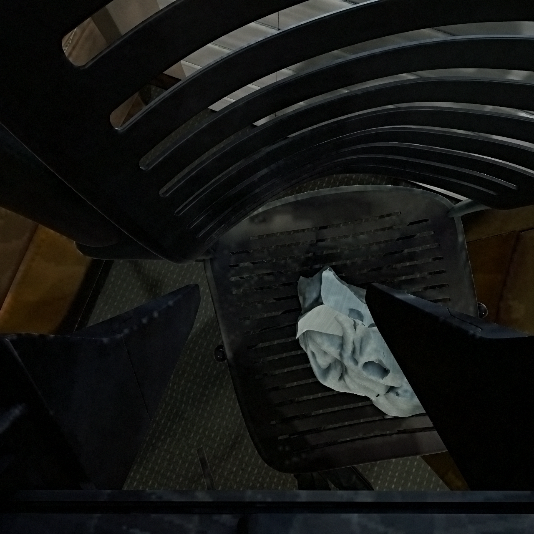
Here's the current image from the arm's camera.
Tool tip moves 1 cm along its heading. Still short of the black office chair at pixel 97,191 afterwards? yep
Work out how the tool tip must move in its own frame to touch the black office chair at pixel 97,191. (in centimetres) left by 10.8 cm, then up by 4.8 cm, then forward by 3.6 cm
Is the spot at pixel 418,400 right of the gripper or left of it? right
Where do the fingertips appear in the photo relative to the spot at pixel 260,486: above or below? above
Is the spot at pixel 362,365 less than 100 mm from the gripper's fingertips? nope
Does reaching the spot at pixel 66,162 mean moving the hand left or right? left
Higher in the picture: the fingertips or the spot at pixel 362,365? the fingertips
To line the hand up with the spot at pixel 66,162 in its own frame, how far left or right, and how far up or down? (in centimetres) left by 10.8 cm, then up by 6.3 cm
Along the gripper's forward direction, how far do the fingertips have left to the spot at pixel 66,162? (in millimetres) 21 mm
